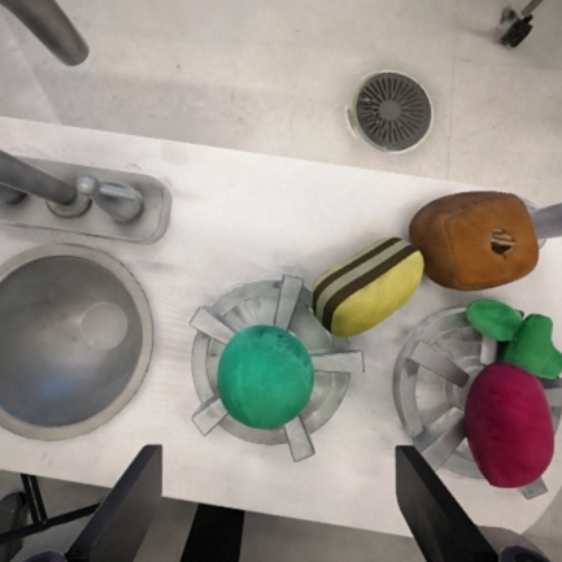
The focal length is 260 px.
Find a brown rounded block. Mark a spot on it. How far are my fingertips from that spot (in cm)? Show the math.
Where the fingertips would meet: at (280, 446), depth ≈ 10.6 cm
Brown rounded block: at (460, 256), depth ≈ 17.4 cm
Forward = object depth − fingertip depth = 17.4 − 10.6 = 6.8 cm
Right of the fingertips ≈ 12.4 cm
Down from the fingertips ≈ -8.0 cm
Straight-line distance = √(forward² + right² + down²) = √(6.8² + 12.4² + (-8.0)²) = 16.2 cm
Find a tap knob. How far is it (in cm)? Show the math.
Pixel: (127, 209)
Edges: (76, 180), (142, 213)
Apparent size = √((142 − 76)² + (213 − 180)²) = 74 px
Physical size ≈ 5.3 cm
Distance from the camera = focal length × physical size ÷ apparent size = 260 × 5.3 ÷ 74 = 18.6 cm
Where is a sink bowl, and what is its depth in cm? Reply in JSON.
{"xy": [42, 379], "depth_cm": 24.9}
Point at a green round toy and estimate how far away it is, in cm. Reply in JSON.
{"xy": [264, 364], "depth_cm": 14.8}
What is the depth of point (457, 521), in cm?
6.4
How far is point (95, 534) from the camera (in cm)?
6.1
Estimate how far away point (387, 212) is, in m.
0.230
